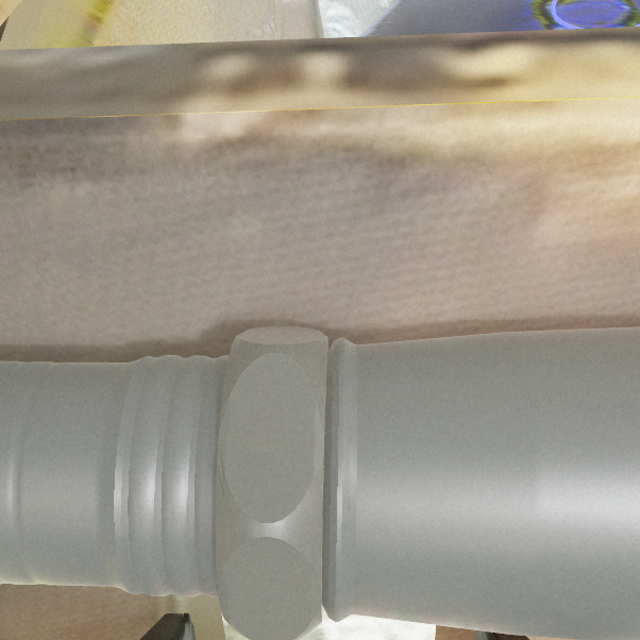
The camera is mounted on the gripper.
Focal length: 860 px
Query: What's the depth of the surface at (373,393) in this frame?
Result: 93 millimetres
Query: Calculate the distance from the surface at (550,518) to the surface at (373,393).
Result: 22 millimetres
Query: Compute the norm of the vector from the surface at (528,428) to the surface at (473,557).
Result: 14 millimetres
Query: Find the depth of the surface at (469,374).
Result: 94 millimetres
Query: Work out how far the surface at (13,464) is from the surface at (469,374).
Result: 50 millimetres
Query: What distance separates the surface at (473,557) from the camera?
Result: 88 millimetres
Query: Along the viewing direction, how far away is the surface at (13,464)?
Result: 93 millimetres
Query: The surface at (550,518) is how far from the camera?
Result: 87 millimetres
